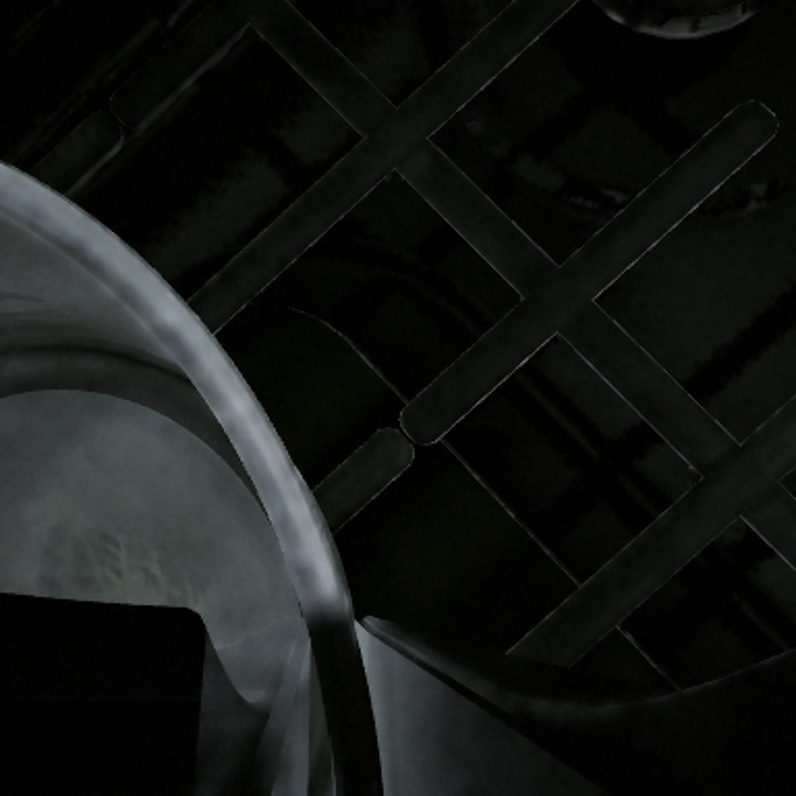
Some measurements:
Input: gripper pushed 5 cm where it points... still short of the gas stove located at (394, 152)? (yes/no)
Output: Yes
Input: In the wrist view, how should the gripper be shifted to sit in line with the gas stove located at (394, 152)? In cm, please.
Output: 1.8 to the right and 3.9 up
